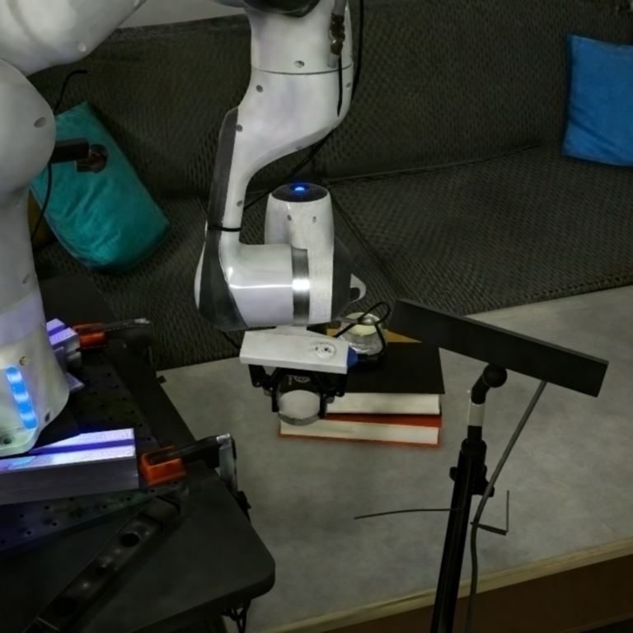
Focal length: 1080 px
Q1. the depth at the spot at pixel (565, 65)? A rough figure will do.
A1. 2.4m.

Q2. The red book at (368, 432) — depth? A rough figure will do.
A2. 1.6m.

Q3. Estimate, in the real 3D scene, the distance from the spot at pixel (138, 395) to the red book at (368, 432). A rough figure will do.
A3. 0.5m.

